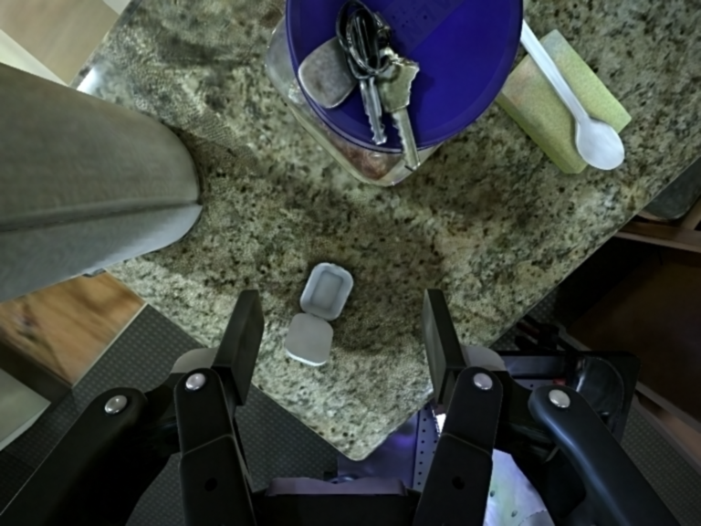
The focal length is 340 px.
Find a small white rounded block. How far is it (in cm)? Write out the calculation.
Location: (320, 284)
Edges: (302, 362), (335, 264)
Size in the image = √((335 - 302)² + (362 - 264)²) = 103 px
True size ≈ 10.2 cm
Distance from the camera = focal length × true size / size in the image = 340 × 10.2 / 103 = 33.7 cm
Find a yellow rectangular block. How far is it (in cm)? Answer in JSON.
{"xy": [528, 82], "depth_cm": 30.9}
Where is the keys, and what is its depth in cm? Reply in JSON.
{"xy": [393, 83], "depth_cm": 16.0}
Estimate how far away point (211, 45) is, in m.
0.311
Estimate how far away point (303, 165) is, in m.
0.339
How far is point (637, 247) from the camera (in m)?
1.399
